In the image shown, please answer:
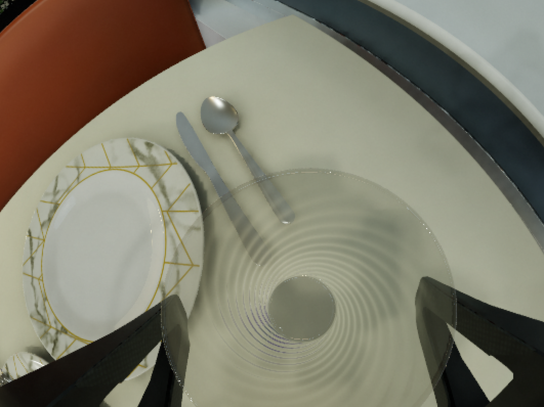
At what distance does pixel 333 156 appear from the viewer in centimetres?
25.0

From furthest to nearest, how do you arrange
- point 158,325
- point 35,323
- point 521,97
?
point 35,323 > point 521,97 > point 158,325

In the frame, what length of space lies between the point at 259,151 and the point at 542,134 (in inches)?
10.28

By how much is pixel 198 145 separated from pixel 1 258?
1.183 ft

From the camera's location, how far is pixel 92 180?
0.829 ft

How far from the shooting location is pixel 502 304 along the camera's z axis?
17.5 centimetres

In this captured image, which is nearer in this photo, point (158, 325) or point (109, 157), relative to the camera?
point (158, 325)

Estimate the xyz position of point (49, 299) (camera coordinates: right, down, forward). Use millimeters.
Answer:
(-244, 99, 204)

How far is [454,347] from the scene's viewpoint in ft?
0.23

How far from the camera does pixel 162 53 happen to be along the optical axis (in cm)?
60.4

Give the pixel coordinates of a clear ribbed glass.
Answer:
(320, 290)

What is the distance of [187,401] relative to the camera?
17.5cm

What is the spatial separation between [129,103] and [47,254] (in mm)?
219

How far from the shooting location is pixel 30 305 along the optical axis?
0.641 feet

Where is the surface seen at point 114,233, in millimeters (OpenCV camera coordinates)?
(-159, 29, 233)

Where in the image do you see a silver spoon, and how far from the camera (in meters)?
(212,108), 0.279 meters

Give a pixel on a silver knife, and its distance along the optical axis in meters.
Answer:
(183, 129), 0.278 meters

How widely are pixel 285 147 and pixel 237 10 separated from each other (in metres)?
0.58

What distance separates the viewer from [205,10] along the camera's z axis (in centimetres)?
60.4

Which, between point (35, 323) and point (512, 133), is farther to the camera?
point (512, 133)
